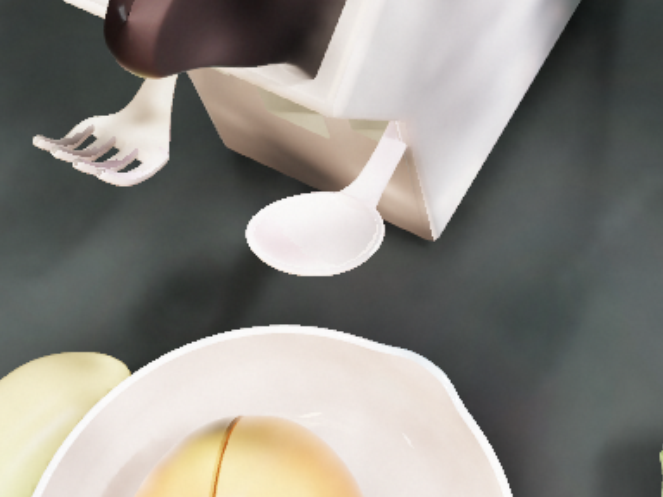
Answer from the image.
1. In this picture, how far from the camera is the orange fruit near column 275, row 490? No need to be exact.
Its depth is about 24 centimetres.
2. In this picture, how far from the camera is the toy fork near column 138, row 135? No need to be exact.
Its depth is about 27 centimetres.
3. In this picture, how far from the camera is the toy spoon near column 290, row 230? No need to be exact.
Its depth is about 25 centimetres.
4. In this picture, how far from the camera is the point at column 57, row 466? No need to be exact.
Its depth is about 28 centimetres.
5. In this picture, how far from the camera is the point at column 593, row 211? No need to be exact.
Its depth is about 32 centimetres.
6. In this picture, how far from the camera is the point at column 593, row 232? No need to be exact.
Its depth is about 32 centimetres.
